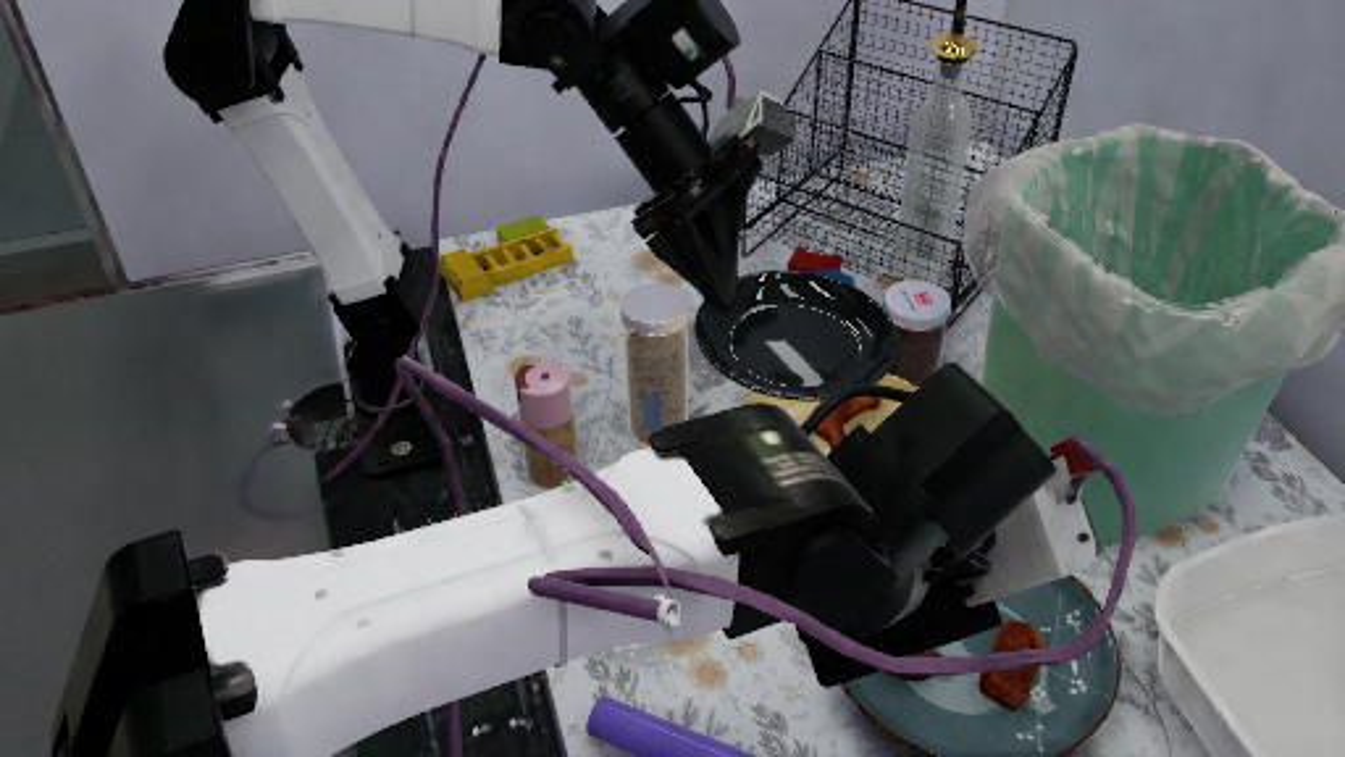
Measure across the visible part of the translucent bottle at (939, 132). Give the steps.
Physical size ≈ 16.2 cm
Opposite edges: (924, 228), (951, 66)
Size in the image = sqrt((951 - 924)^2 + (228 - 66)^2) = 164 px
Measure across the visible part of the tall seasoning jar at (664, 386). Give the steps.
Physical size ≈ 5.3 cm
Opposite edges: (628, 388), (687, 385)
Size in the image = sqrt((687 - 628)^2 + (388 - 385)^2) = 59 px
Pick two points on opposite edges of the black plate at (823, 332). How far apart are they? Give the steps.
Physical size ≈ 15.1 cm
Opposite edges: (696, 336), (897, 336)
Size in the image = 897 - 696 = 201 px
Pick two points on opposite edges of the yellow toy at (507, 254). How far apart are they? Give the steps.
Physical size ≈ 14.0 cm
Opposite edges: (446, 278), (559, 234)
Size in the image = sqrt((559 - 446)^2 + (278 - 234)^2) = 121 px
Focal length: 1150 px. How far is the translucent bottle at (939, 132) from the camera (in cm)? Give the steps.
Distance from the camera = focal length * physical size / size in the image = 1150 * 16.2 / 164 = 113.6 cm
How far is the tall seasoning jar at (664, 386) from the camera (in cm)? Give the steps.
Distance from the camera = focal length * physical size / size in the image = 1150 * 5.3 / 59 = 103.3 cm
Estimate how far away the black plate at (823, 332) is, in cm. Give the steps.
Distance from the camera = focal length * physical size / size in the image = 1150 * 15.1 / 201 = 86.4 cm
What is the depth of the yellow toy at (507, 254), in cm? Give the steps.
Distance from the camera = focal length * physical size / size in the image = 1150 * 14.0 / 121 = 133.1 cm
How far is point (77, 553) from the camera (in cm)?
97.8
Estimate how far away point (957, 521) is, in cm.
48.4
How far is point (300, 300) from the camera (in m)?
1.25
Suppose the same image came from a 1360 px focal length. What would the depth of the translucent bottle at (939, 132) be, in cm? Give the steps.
Distance from the camera = focal length * physical size / size in the image = 1360 * 16.2 / 164 = 134.3 cm
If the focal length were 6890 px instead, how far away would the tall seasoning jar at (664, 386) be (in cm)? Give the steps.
Distance from the camera = focal length * physical size / size in the image = 6890 * 5.3 / 59 = 618.9 cm
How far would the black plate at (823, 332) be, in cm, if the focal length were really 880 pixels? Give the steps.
Distance from the camera = focal length * physical size / size in the image = 880 * 15.1 / 201 = 66.1 cm
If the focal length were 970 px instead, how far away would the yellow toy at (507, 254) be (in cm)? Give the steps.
Distance from the camera = focal length * physical size / size in the image = 970 * 14.0 / 121 = 112.2 cm
